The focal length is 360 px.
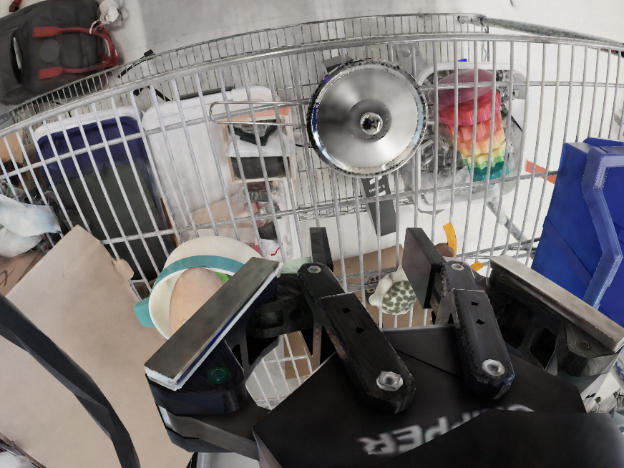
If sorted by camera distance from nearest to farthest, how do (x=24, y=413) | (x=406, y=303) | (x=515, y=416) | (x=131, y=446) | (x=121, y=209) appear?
1. (x=515, y=416)
2. (x=131, y=446)
3. (x=24, y=413)
4. (x=406, y=303)
5. (x=121, y=209)

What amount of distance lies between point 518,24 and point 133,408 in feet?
3.158

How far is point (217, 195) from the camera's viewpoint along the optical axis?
79.3 cm

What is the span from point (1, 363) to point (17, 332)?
0.305 metres

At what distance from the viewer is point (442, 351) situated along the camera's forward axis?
0.090 m

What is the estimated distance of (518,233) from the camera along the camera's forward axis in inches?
32.18

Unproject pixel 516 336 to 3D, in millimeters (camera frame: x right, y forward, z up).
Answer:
(79, 122, -40)

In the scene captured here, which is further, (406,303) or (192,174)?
(192,174)

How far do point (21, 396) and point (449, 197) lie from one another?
0.935 metres

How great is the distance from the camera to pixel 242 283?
4.28 inches

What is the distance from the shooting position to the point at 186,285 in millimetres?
274

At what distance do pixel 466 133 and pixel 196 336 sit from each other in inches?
29.09

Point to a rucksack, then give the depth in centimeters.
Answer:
(56, 33), 68.9 centimeters

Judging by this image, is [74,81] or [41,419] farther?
[74,81]

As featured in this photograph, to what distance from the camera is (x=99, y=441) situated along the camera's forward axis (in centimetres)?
32.2

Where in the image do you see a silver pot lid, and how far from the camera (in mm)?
[381,122], 261 mm

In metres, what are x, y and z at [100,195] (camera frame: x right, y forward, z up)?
(-0.467, 0.710, 0.082)

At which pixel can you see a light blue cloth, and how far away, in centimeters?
(2, 215), 28.9 centimeters

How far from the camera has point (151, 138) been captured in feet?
2.259

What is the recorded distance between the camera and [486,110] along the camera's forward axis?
2.103 feet
